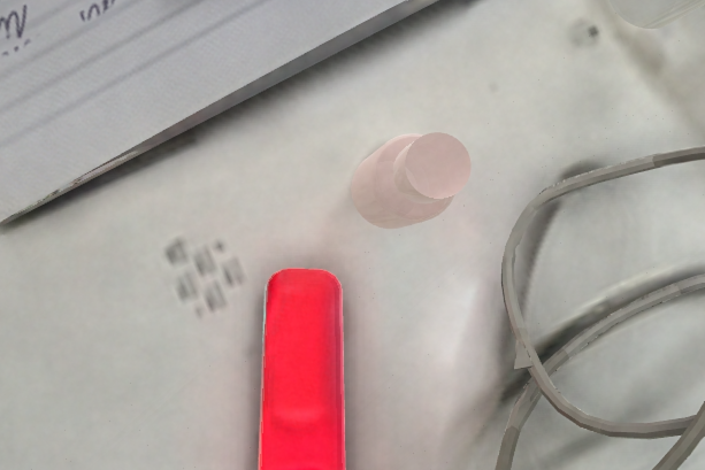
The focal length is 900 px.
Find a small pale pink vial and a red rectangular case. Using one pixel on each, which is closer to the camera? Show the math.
Small pale pink vial: pixel (416, 177), depth ≈ 18.7 cm
Red rectangular case: pixel (303, 348), depth ≈ 22.3 cm
Depths: 18.7 < 22.3
Closer to the camera: small pale pink vial
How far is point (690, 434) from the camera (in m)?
0.18
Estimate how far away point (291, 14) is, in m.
0.22
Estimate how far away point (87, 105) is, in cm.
22.6
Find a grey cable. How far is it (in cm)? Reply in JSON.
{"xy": [675, 457], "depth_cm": 18.2}
